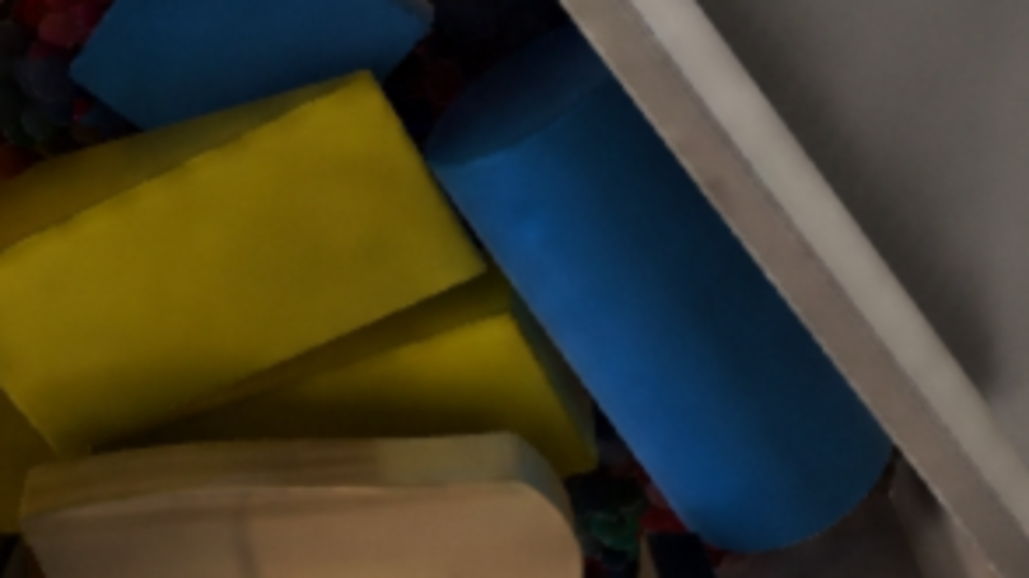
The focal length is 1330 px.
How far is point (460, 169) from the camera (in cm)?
14.2
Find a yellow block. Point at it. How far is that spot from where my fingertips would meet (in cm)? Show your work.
Where the fingertips would meet: at (335, 556), depth ≈ 17.2 cm
Yellow block: at (127, 289), depth ≈ 15.5 cm
Forward = object depth - fingertip depth = 15.5 - 17.2 = -1.7 cm
Right of the fingertips ≈ -2.4 cm
Down from the fingertips ≈ -3.7 cm
Distance = sqrt(forward^2 + right^2 + down^2) = sqrt((-1.7)^2 + (-2.4)^2 + (-3.7)^2) = 4.7 cm
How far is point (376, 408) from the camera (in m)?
0.166
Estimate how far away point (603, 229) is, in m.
0.140
